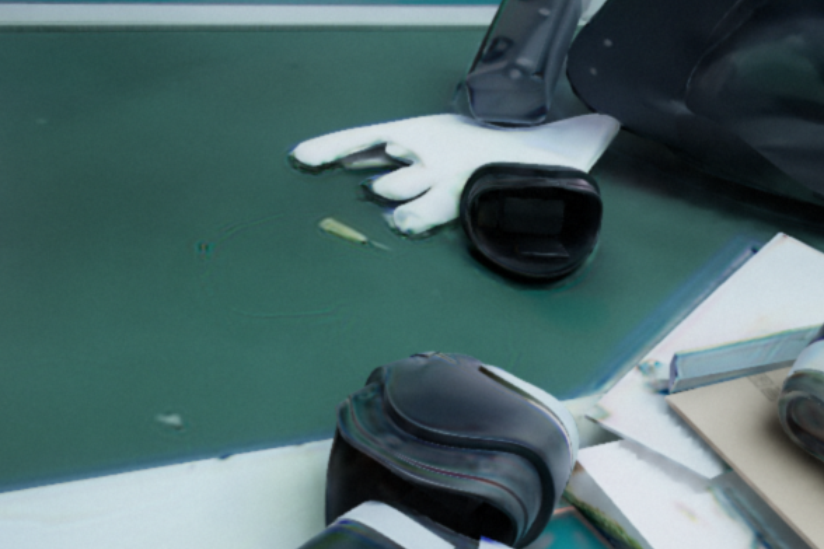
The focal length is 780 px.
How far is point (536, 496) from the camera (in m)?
0.17
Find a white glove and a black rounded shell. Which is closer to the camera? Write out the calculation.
White glove: at (443, 153), depth ≈ 36.2 cm
Black rounded shell: at (558, 202), depth ≈ 30.2 cm
Depths: 30.2 < 36.2
Closer to the camera: black rounded shell
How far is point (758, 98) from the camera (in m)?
0.43
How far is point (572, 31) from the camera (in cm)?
42.4
